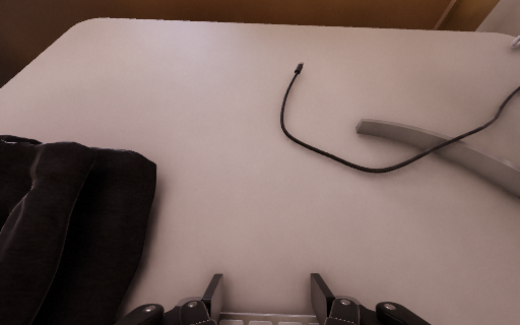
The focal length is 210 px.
> What advance is still needed to bring the fingertips level with the monitor stand at (482, 161) in centimeters?
2.8
> Is the monitor stand at (482, 161) on the gripper's right or left side?
right
> distance from fingertips to point (230, 264) in centimeters?
3.1
> Point (374, 235) sideways from the fingers: how far in centimeters?
8.8 right
